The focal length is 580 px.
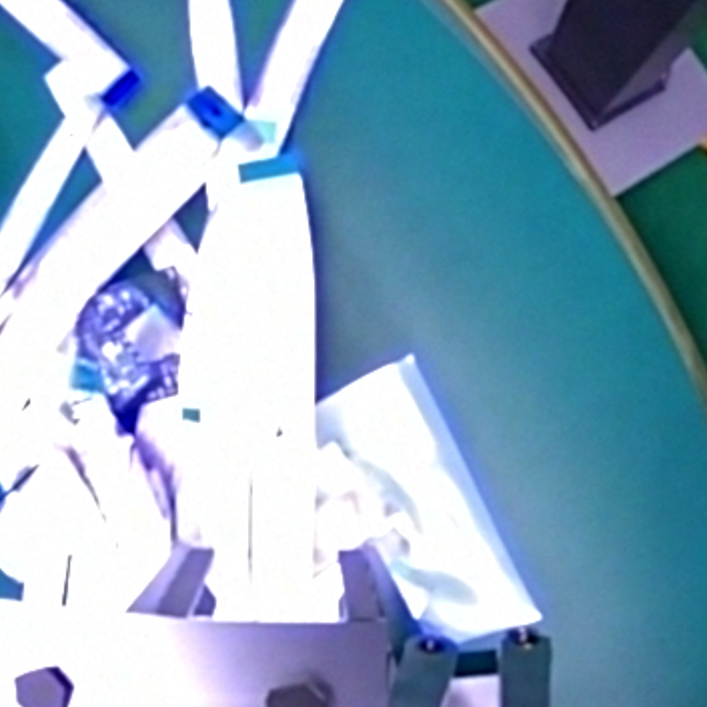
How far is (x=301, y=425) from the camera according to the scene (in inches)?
6.86

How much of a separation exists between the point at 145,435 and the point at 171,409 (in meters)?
0.013

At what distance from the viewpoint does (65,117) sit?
0.621 ft

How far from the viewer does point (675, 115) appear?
91.2cm

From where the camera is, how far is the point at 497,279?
0.579ft

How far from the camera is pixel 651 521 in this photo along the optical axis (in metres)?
0.173

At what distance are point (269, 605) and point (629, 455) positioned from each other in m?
0.126

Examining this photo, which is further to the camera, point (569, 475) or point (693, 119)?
point (693, 119)

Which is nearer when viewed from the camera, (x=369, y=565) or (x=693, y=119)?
(x=369, y=565)

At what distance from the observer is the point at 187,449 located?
181 mm

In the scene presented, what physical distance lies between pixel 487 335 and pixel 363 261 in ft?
0.146

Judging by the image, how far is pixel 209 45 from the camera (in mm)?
181

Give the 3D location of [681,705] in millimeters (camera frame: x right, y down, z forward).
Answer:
(132, 132, 173)

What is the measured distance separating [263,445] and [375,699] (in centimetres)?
14.5

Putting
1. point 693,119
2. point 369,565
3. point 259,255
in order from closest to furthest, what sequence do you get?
point 369,565 < point 259,255 < point 693,119

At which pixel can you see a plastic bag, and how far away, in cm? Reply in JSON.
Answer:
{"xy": [425, 491], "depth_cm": 17.8}

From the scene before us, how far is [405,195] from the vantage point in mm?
178

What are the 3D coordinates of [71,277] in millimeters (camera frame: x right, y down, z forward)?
(-94, -27, 179)
